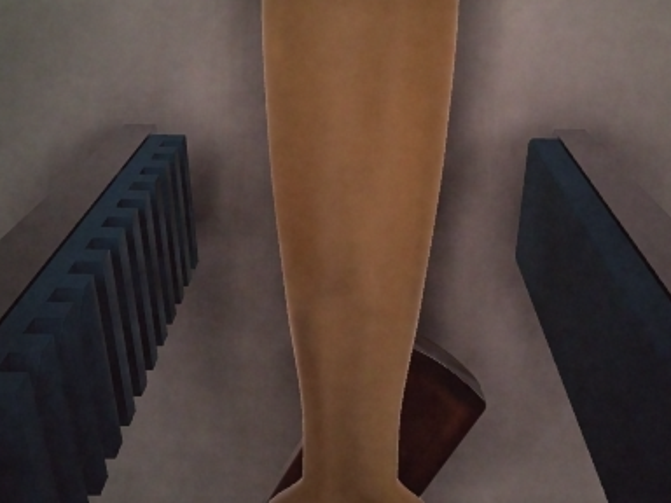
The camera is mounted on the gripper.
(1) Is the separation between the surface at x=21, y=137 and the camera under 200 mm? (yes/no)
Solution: yes
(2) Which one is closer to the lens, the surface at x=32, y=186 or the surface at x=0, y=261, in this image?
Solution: surface at x=0, y=261
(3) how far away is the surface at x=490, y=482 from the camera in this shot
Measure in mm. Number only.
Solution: 101
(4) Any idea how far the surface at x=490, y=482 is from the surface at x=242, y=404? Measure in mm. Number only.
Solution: 35
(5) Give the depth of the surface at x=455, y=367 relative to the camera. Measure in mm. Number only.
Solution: 94
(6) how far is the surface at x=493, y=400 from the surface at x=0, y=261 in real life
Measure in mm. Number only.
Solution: 65
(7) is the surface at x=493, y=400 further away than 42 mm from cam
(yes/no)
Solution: yes
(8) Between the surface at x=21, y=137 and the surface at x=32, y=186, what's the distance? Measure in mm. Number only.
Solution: 6
